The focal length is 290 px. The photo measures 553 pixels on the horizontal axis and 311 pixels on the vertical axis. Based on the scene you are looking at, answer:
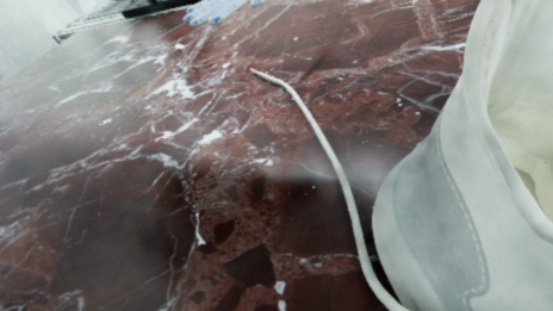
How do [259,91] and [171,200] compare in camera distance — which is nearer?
[171,200]

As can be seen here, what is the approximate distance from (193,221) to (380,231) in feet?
0.409

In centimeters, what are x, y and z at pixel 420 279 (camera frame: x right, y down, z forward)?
(4.9, 4.2, 9.1)

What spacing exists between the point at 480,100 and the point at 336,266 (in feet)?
0.337

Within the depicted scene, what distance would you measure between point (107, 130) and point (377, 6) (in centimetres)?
31.6

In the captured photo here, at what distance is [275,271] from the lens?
146mm

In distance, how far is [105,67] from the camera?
47.7 centimetres

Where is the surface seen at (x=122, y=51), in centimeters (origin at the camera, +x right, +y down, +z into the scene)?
(-23.9, -16.0, 50.6)

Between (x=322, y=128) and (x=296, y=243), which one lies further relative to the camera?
(x=322, y=128)

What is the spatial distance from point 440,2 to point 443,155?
278mm

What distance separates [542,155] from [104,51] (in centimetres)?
60.7

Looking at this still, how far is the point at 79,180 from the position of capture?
275 mm

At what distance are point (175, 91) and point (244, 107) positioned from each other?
11.1 centimetres

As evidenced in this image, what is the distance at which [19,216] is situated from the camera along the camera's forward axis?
0.874 ft

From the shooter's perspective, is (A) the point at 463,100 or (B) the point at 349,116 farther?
(B) the point at 349,116

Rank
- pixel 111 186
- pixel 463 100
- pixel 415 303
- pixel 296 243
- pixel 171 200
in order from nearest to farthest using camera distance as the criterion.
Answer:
pixel 463 100 → pixel 415 303 → pixel 296 243 → pixel 171 200 → pixel 111 186

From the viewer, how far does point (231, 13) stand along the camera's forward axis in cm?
46.5

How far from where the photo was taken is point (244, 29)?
40.3 cm

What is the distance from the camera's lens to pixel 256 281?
14.6cm

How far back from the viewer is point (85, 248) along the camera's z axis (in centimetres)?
21.0

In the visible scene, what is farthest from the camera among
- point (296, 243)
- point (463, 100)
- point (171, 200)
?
point (171, 200)

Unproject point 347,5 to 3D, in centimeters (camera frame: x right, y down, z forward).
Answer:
(8.6, -17.5, 35.0)

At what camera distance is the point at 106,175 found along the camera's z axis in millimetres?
265
